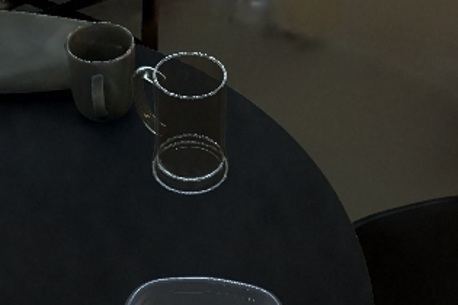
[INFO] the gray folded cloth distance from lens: 1.5 m.
